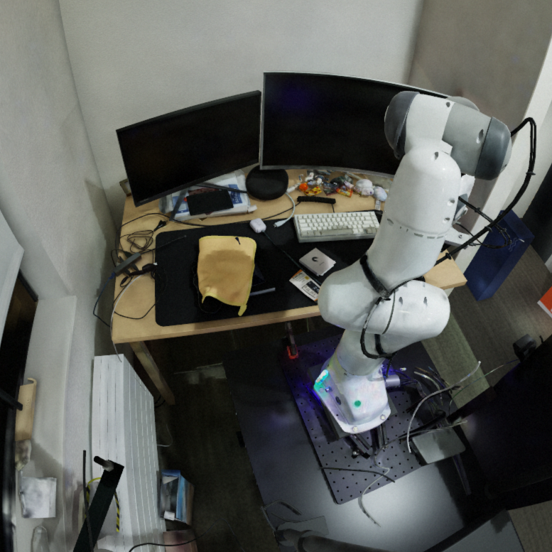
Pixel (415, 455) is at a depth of 79.4 cm.
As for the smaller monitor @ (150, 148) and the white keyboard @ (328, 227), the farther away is the white keyboard.
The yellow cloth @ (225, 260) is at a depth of 107.9 cm.
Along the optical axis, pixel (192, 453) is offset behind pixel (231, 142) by 21.5 cm.
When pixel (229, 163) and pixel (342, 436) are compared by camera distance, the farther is pixel (229, 163).
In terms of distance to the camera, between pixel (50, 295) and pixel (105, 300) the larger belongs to pixel (105, 300).
